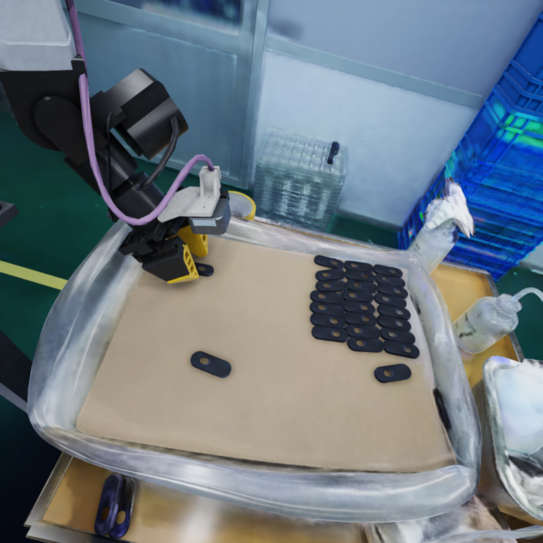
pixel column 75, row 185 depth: 171.8 cm.
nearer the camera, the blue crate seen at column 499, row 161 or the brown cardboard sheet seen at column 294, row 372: The brown cardboard sheet.
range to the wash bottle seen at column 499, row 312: 45.1 cm.
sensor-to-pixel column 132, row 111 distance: 31.1 cm.
